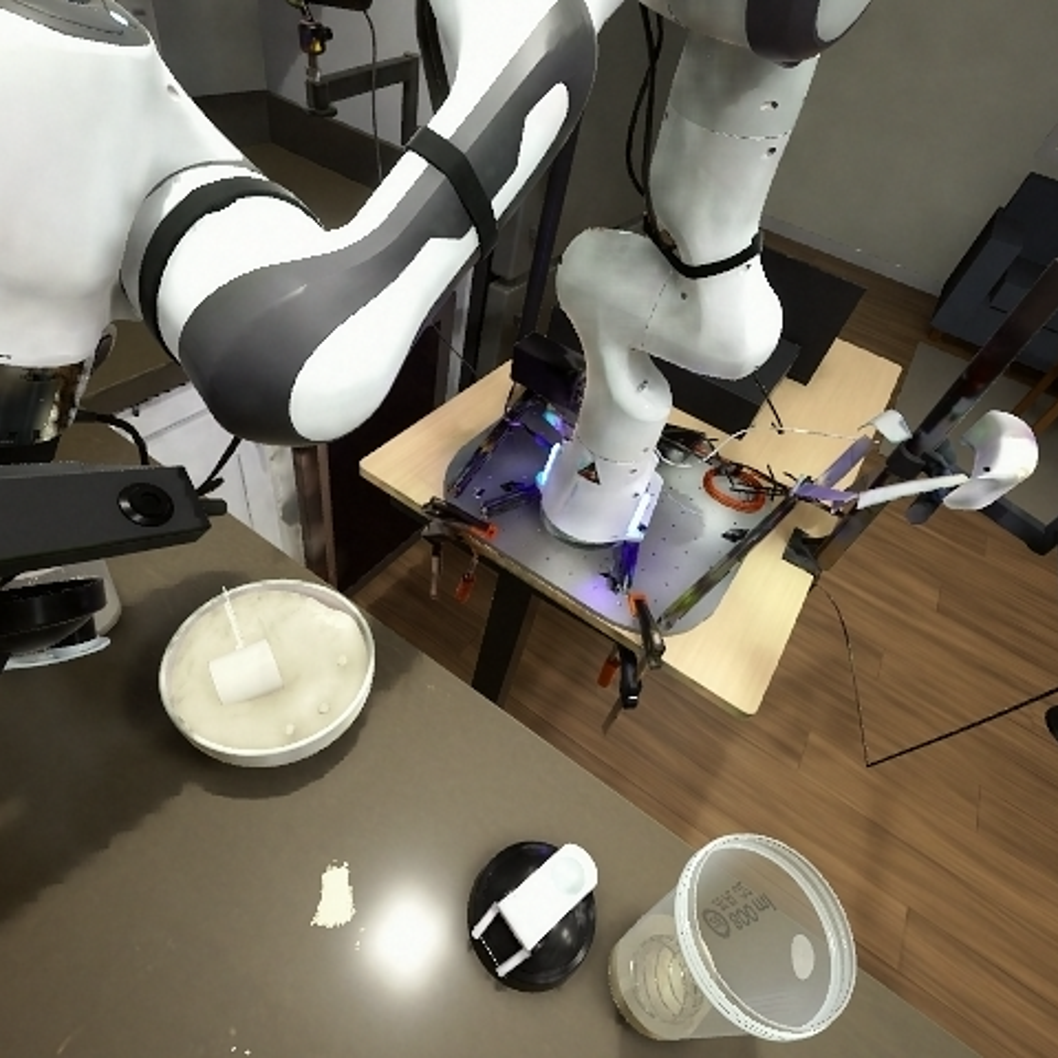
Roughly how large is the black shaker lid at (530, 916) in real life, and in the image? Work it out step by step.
True size ≈ 9.5 cm
Endpoints: (467, 914), (595, 919)
Apparent size = sqrt((595 - 467)^2 + (919 - 914)^2) = 128 px
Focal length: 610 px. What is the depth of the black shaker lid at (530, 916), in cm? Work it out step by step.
Distance from the camera = focal length * true size / apparent size = 610 * 9.5 / 128 = 45.3 cm
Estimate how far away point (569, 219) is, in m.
1.50
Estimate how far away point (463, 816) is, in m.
0.51
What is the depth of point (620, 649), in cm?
89.2
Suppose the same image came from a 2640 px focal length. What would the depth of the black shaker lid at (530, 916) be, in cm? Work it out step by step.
Distance from the camera = focal length * true size / apparent size = 2640 * 9.5 / 128 = 195.9 cm
